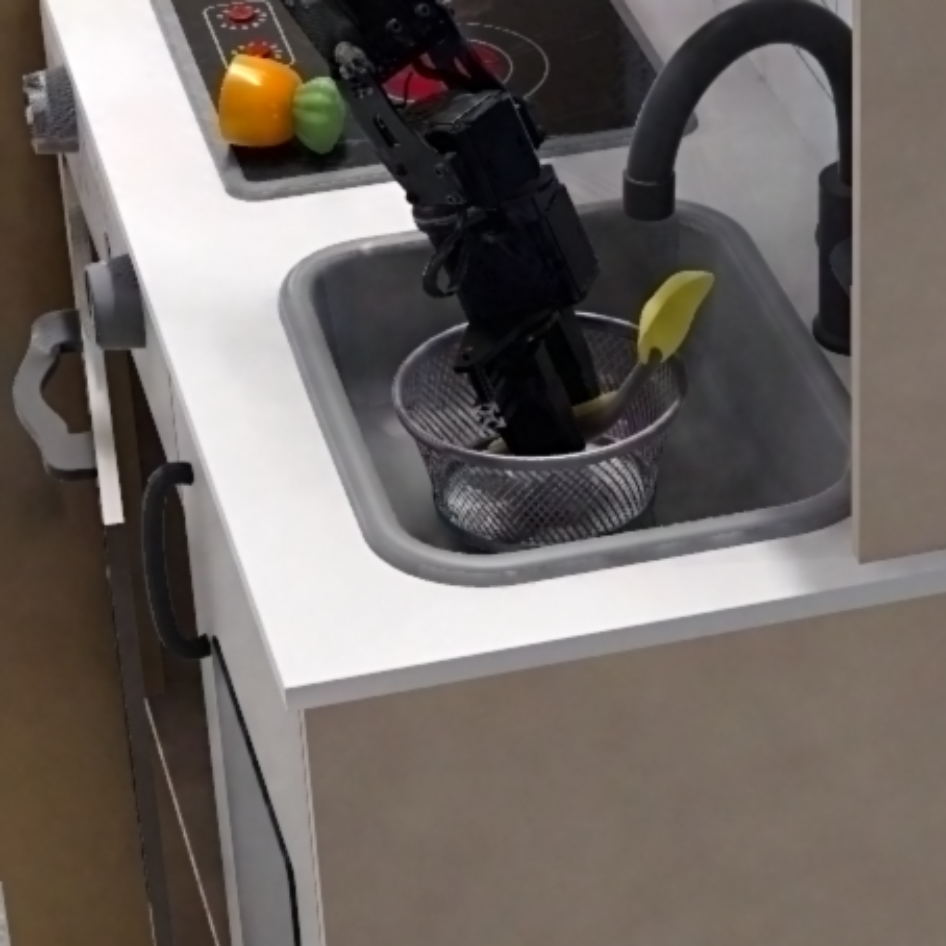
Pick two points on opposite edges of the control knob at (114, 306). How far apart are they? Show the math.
Actual size ≈ 3.8 cm
Opposite edges: (107, 258), (122, 349)
Apparent size = √((122 - 107)² + (349 - 258)²) = 92 px
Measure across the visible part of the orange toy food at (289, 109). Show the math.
Actual size ≈ 5.0 cm
Opposite edges: (221, 95), (343, 120)
Apparent size = √((343 - 221)² + (120 - 95)²) = 125 px
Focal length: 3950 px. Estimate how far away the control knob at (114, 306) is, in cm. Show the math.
Depth = focal length · actual size / apparent size = 3950 · 3.8 / 92 = 163.2 cm
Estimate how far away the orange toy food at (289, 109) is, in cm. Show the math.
Depth = focal length · actual size / apparent size = 3950 · 5.0 / 125 = 158.0 cm
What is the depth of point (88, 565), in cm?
203.5
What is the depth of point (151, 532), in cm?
153.3
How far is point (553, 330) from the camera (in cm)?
147.4
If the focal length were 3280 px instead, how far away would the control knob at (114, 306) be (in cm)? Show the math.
Depth = focal length · actual size / apparent size = 3280 · 3.8 / 92 = 135.5 cm
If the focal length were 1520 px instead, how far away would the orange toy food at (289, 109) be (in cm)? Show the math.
Depth = focal length · actual size / apparent size = 1520 · 5.0 / 125 = 60.8 cm
